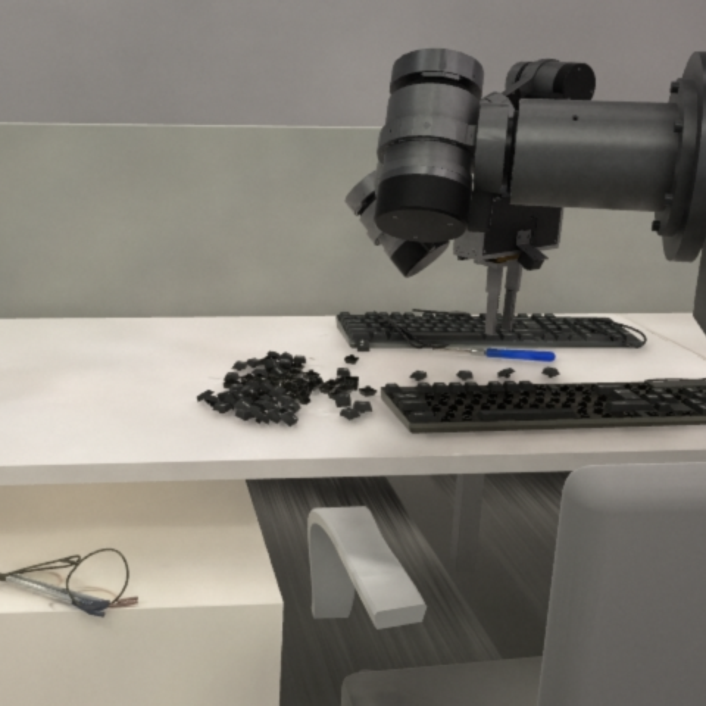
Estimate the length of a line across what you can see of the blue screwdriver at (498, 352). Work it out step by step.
True span ≈ 16.1 cm
Edges: (439, 348), (555, 357)
Span in pixels = √((555 − 439)² + (357 − 348)²) = 116 px
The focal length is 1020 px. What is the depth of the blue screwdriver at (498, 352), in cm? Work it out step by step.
Distance = focal length × true span / span in pixels = 1020 × 16.1 / 116 = 141.6 cm
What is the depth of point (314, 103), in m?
3.027
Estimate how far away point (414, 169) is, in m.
0.781
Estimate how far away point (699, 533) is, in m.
0.523
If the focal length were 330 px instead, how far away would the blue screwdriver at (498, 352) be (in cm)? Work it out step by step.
Distance = focal length × true span / span in pixels = 330 × 16.1 / 116 = 45.8 cm
